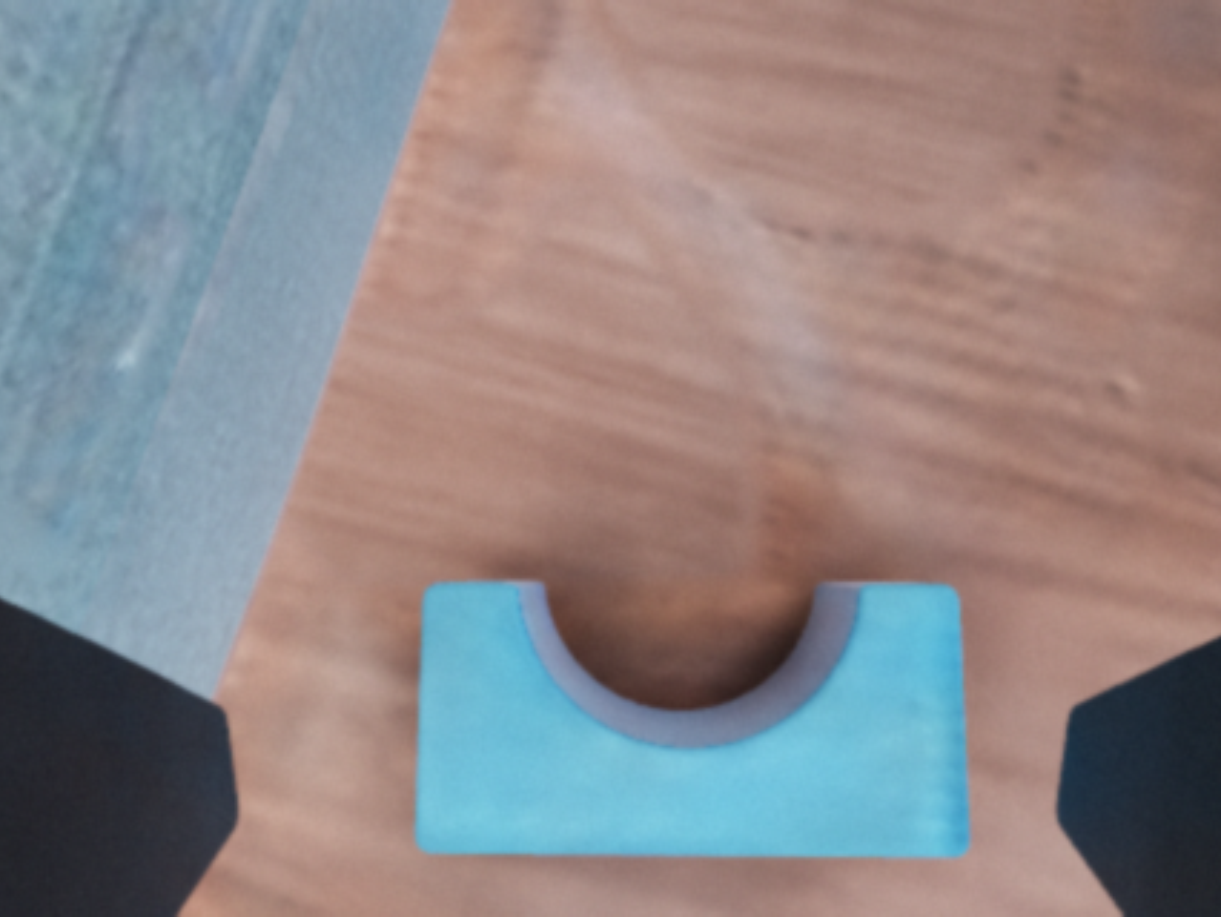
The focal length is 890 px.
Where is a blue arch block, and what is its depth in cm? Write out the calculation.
Pixel: (824, 769)
Endpoints: (419, 719), (965, 719)
Apparent size = 965 - 419 = 546 px
True size ≈ 6.2 cm
Distance = focal length · true size / apparent size = 890 · 6.2 / 546 = 10.1 cm
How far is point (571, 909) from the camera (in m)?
0.13
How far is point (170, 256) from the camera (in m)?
0.22
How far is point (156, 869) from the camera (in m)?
0.07
